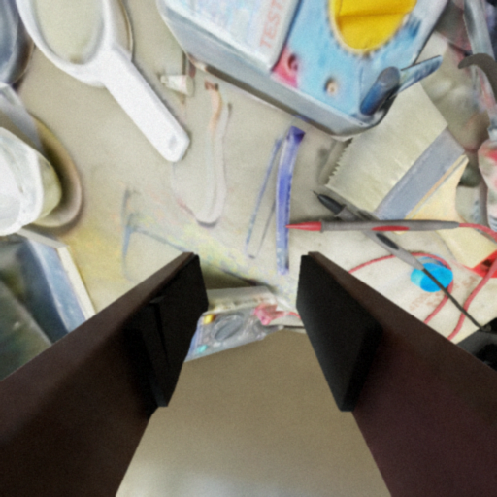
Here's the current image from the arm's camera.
- What lateral offset separates the white bowl near (46,182) from the gripper's fingertips? [m] Leave out the unit. Positive means right.
= -0.200
- What's the along-axis gap between the gripper tips and the red multimeter lead wire near (482,282)? [m] Leave out the unit.
= 0.085
- Given the wrist camera frame, should the end effector be moved up or down to point directly at the red multimeter probe near (394,222)?
= up
- how about the red multimeter lead wire near (482,282), up or down from the gripper's centerline in the gripper cam?
= down
- Which is closer to your fingertips, the white magnifying glass near (84,54) or the black multimeter probe near (394,251)?
= black multimeter probe
- How far left/right must the TCP travel to sit in line with the blue strip near (285,185)? [m] Leave out the unit. Count right as positive.
= 0.034
- Are you pointing at the surface at (336,29) closely enough that the miss is under 0.05 meters?
= No
